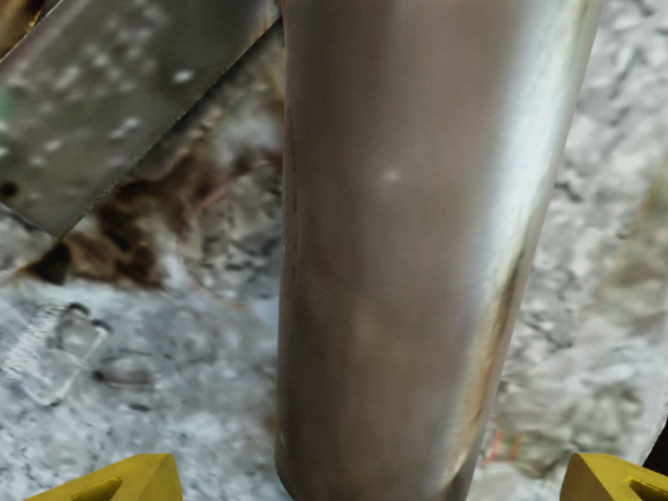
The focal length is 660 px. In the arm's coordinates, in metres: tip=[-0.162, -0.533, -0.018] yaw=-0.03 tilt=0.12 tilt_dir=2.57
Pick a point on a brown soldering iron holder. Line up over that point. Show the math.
Brown soldering iron holder: pixel (413, 258)
Where the gripper would land: (373, 460)
Error right in the picture ≈ 0.005 m
Error up in the picture ≈ 0.038 m
Picture right, in the arm's axes = (cos(yaw), sin(yaw)) = (cos(-0.03), sin(-0.03)) = (1.000, -0.030)
Picture up, in the arm's axes = (-sin(yaw), cos(yaw)) = (0.030, 1.000)
Move = error right × picture right + error up × picture up = 0.005 × (1.000, -0.030) + 0.038 × (0.030, 1.000) = (0.006, 0.038) m
Target = tip + move = (-0.162, -0.533) + (0.006, 0.038) = (-0.156, -0.495) m
Distance to move = √(0.006² + 0.038²) = 0.038 m
Already lined up (within 0.02 m)? 0.038 ≥ 0.02, so no
